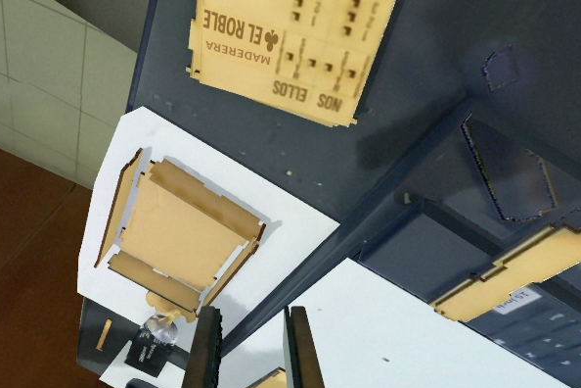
In the image seen by the wrist camera, must the arm shift upward or downward to aim at the black glue tube at pixel (160, 330)? Move the hand down.
Does the wooden panel at pixel (197, 28) appear on the left or right relative to the tool tip? left
Forward distance along the gripper's axis, fingertips to pixel (258, 370)? About 16.3 centimeters, forward only.
From the jaws, how far left or right is the black glue tube at pixel (160, 330)? Approximately 9.4 centimeters left.
Would the gripper have to move left or right to meet pixel (369, 275)? I'm going with right.
How far would the fingers have to move in a straight line to touch pixel (295, 229)? About 11.9 centimeters from pixel (295, 229).
